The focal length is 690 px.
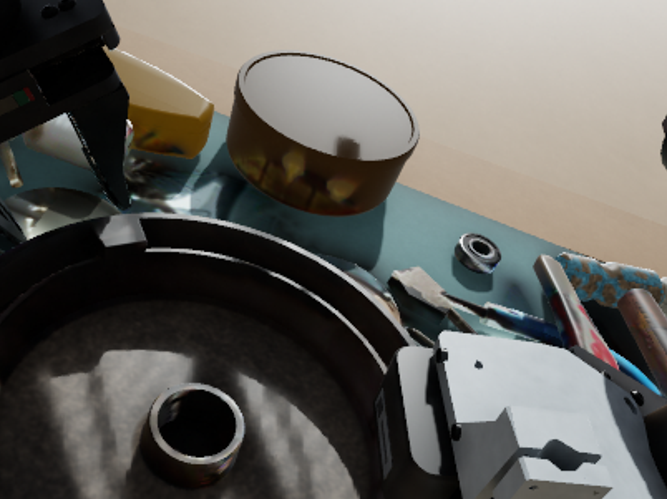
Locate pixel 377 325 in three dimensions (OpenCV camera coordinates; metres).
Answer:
(0.019, 0.033, 0.300)

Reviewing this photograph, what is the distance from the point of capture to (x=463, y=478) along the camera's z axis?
0.533 feet

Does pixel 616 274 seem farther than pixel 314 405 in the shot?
Yes

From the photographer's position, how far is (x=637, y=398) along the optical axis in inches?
9.34

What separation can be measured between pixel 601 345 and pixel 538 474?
24.3cm

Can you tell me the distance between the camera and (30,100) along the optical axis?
22.5cm

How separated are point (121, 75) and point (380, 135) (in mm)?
154

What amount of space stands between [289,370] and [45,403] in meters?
0.100

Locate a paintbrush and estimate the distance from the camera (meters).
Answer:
[546, 266], 0.400 meters

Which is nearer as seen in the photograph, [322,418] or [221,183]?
[322,418]

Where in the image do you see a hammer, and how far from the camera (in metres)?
(657, 345), 0.387 metres

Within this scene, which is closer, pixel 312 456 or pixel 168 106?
pixel 312 456

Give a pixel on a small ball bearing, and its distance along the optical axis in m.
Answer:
(481, 247), 0.434 m

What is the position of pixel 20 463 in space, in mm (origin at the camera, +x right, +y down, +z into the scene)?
(-108, 74, 236)

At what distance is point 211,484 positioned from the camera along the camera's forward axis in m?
0.252

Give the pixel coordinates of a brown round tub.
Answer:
(302, 148)

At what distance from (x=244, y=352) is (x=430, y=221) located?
0.629ft

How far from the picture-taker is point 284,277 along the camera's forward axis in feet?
0.998

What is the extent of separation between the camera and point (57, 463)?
0.790ft

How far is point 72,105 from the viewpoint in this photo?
9.23 inches

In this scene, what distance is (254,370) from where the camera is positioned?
29.7 cm
